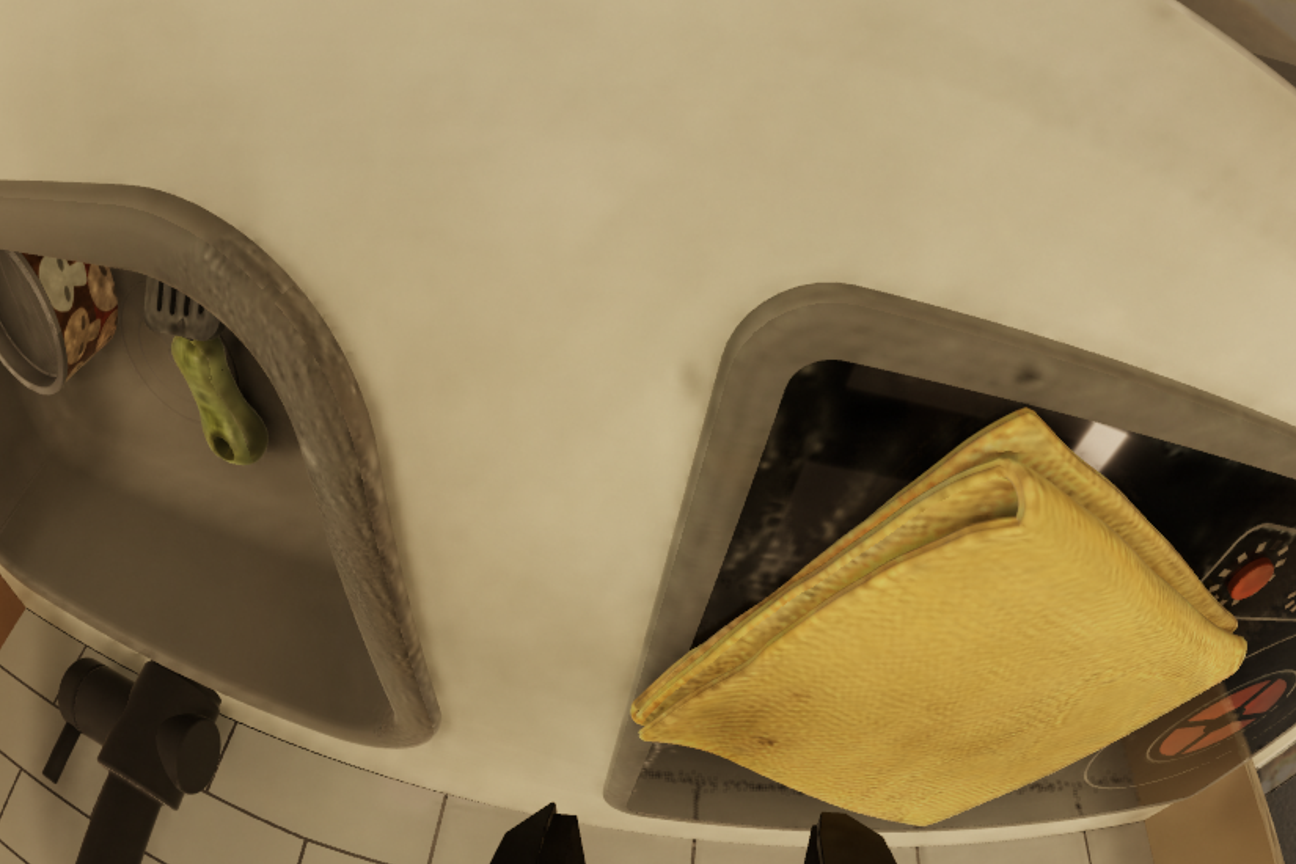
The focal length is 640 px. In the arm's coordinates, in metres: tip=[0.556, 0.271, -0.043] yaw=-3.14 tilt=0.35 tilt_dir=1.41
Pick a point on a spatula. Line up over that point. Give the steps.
Spatula: pixel (239, 442)
Where the gripper would land: (695, 710)
Error right in the picture ≈ -0.148 m
Error up in the picture ≈ 0.005 m
Picture right, in the arm's axes = (cos(yaw), sin(yaw)) = (cos(-3.14), sin(-3.14)) = (-1.000, -0.002)
Picture up, in the arm's axes = (-sin(yaw), cos(yaw)) = (0.002, -1.000)
Move = error right × picture right + error up × picture up = -0.148 × (-1.000, -0.002) + 0.005 × (0.002, -1.000) = (0.148, -0.005) m
Target = tip + move = (0.556, 0.271) + (0.148, -0.005) = (0.704, 0.266) m
Length of the move = √(0.148² + (-0.005)²) = 0.148 m
Lined up before moving (within 0.02 m)? 0.148 ≥ 0.02, so no
